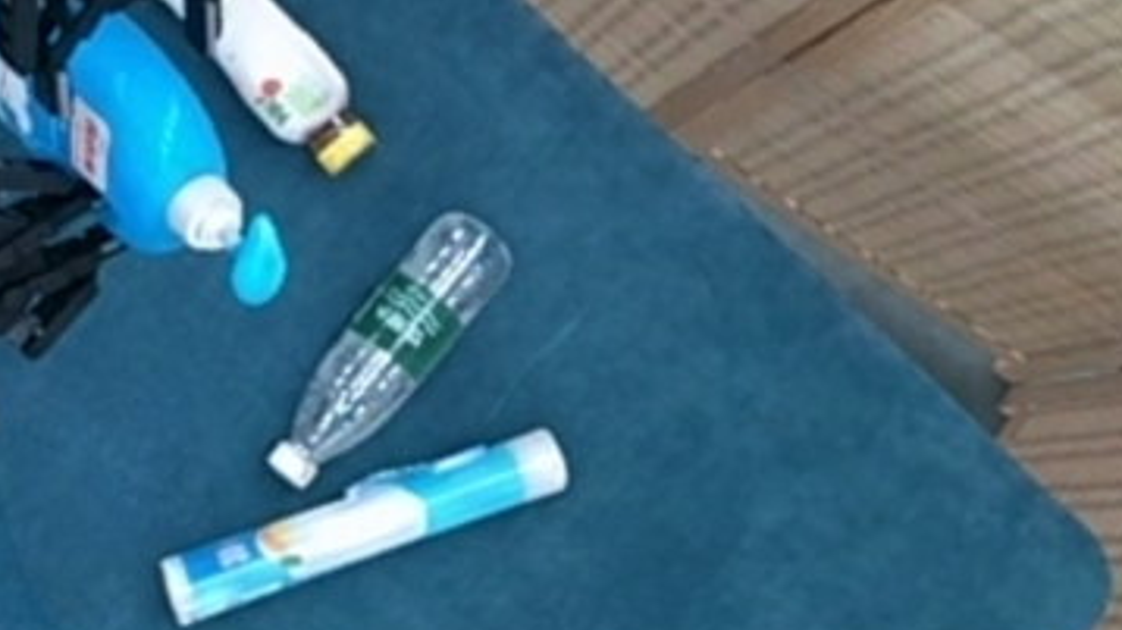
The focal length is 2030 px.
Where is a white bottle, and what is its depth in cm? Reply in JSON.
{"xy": [277, 48], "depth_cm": 144.0}
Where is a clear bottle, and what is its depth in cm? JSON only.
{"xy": [434, 274], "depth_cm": 144.0}
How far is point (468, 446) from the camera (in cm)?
149.6
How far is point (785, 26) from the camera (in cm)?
184.1
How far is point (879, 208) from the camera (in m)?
2.132
